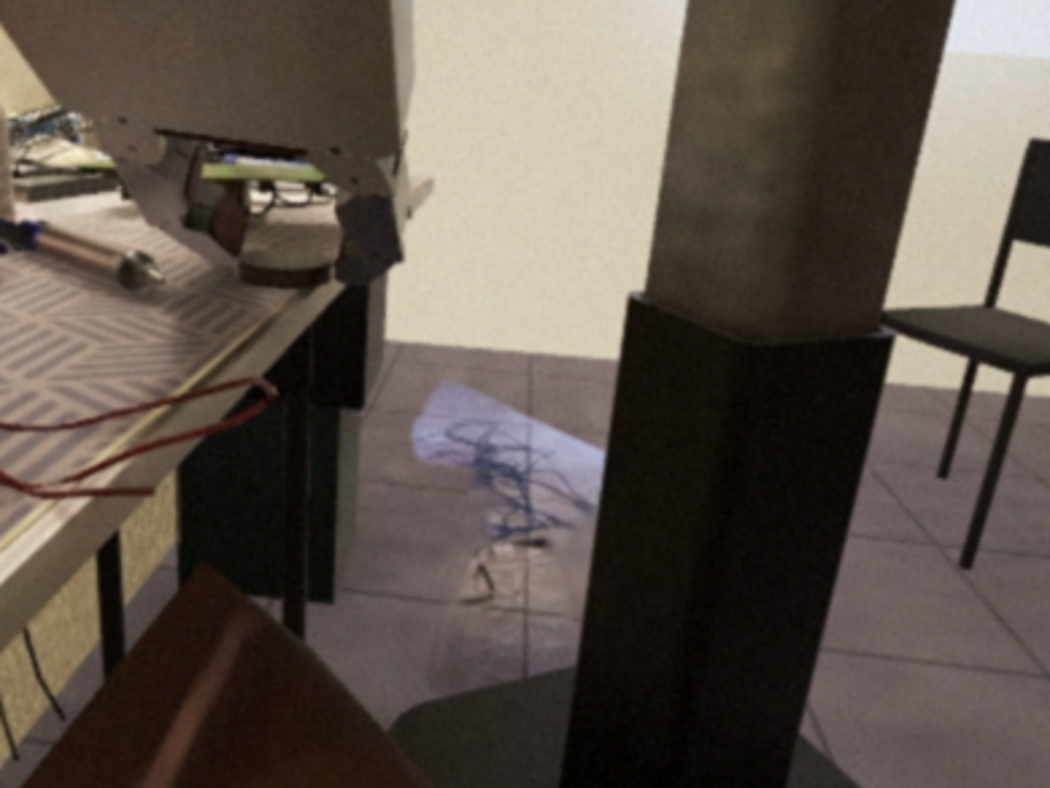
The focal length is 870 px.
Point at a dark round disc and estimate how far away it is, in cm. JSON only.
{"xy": [303, 273], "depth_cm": 50.6}
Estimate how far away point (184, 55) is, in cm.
32.9
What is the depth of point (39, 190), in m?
0.728
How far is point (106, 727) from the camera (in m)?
0.328
